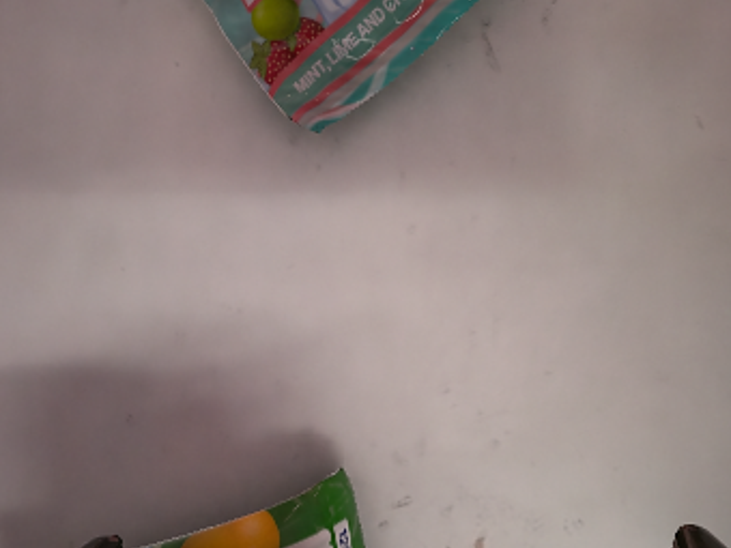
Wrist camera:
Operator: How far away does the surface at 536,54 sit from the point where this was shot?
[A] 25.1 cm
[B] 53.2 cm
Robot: A
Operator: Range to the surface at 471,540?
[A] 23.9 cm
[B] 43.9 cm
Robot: A
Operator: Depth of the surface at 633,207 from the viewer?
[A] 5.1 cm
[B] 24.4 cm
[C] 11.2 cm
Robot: B
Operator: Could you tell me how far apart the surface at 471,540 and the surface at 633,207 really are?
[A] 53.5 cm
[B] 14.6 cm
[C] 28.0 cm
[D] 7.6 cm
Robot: B
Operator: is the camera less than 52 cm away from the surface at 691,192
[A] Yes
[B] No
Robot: A
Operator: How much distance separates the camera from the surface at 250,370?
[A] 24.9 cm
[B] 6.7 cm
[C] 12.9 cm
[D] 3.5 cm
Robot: A
